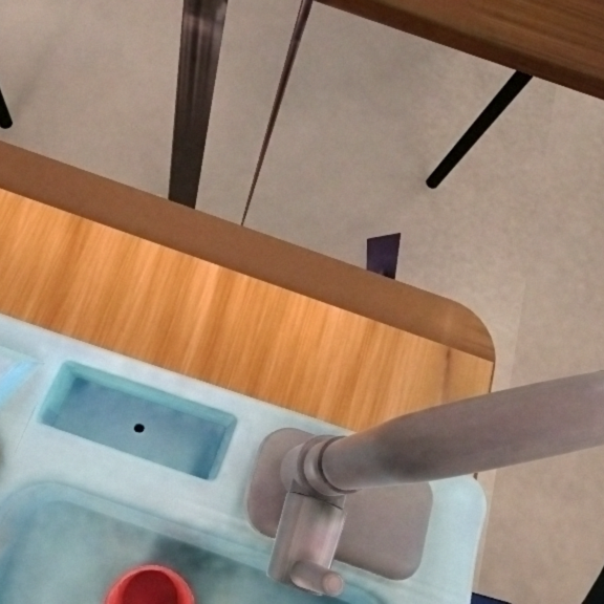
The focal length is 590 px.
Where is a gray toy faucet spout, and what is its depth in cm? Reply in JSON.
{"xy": [478, 443], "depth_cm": 15.0}
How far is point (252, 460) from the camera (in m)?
0.295
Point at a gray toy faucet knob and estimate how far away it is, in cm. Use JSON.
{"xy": [309, 548], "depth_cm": 23.6}
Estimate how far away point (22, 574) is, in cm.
31.3
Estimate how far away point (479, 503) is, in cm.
30.1
